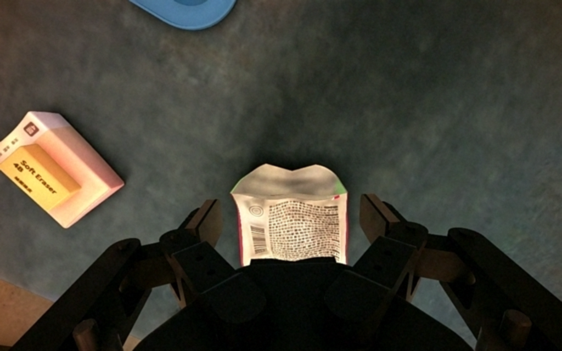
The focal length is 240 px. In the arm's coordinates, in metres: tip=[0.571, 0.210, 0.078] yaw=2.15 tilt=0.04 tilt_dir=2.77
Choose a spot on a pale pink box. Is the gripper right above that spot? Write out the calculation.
Pale pink box: pixel (62, 134)
Spot straight below the gripper: (287, 188)
Offset right in the image ≈ -0.163 m
Offset up in the image ≈ 0.050 m
Image right, in the arm's axes = (cos(yaw), sin(yaw)) = (cos(2.15), sin(2.15)) = (-0.547, 0.837)
Image up, in the arm's axes = (-sin(yaw), cos(yaw)) = (-0.837, -0.547)
Move = offset right * image right + offset up * image up = -0.163 * (-0.547, 0.837) + 0.050 * (-0.837, -0.547) = (0.047, -0.164) m
New position = tip + move = (0.571, 0.210) + (0.047, -0.164) = (0.618, 0.046) m
Length of the move = sqrt(0.047^2 + (-0.164)^2) = 0.171 m
Lined up (within 0.02 m)? 0.171 >= 0.02, so no
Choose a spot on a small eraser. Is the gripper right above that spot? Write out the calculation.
Small eraser: pixel (55, 186)
Spot straight below the gripper: (287, 188)
Offset right in the image ≈ -0.163 m
Offset up in the image ≈ 0.016 m
Image right, in the arm's axes = (cos(yaw), sin(yaw)) = (cos(2.15), sin(2.15)) = (-0.547, 0.837)
Image up, in the arm's axes = (-sin(yaw), cos(yaw)) = (-0.837, -0.547)
Move = offset right * image right + offset up * image up = -0.163 * (-0.547, 0.837) + 0.016 * (-0.837, -0.547) = (0.076, -0.145) m
New position = tip + move = (0.571, 0.210) + (0.076, -0.145) = (0.647, 0.065) m
Length of the move = sqrt(0.076^2 + (-0.145)^2) = 0.164 m
Lined up (within 0.02 m)? 0.164 >= 0.02, so no
